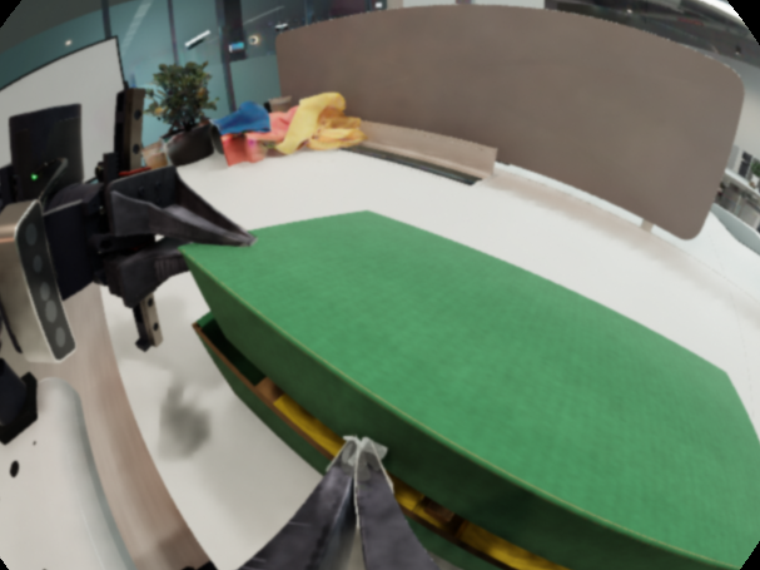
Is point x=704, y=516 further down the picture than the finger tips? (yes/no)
yes
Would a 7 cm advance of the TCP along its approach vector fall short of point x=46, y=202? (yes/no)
no
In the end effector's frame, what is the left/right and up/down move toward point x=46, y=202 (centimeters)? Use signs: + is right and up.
-21.9, 10.1
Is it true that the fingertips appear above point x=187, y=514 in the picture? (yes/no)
yes
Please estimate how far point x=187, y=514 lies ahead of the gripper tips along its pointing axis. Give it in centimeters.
1.0
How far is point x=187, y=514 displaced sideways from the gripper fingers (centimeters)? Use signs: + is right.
-11.9
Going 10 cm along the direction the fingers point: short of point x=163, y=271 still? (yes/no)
no
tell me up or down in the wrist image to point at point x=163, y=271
up
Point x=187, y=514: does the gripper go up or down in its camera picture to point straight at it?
down
